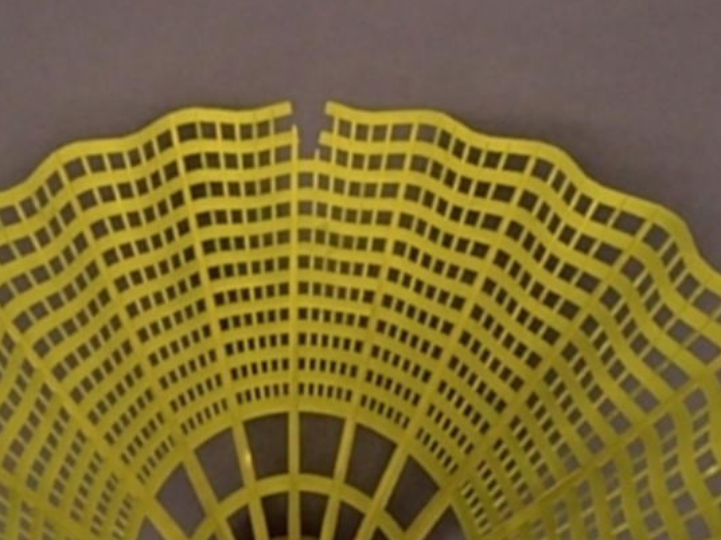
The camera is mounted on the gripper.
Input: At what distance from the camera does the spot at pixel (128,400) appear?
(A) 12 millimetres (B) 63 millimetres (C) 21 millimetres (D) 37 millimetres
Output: B
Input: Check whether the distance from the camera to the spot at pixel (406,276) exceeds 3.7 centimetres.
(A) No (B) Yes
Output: B
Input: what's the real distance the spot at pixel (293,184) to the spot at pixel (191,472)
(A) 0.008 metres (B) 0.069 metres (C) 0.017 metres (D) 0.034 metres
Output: D
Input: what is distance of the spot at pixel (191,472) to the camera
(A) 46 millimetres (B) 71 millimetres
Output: B
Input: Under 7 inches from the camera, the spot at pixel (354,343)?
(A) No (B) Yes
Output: B
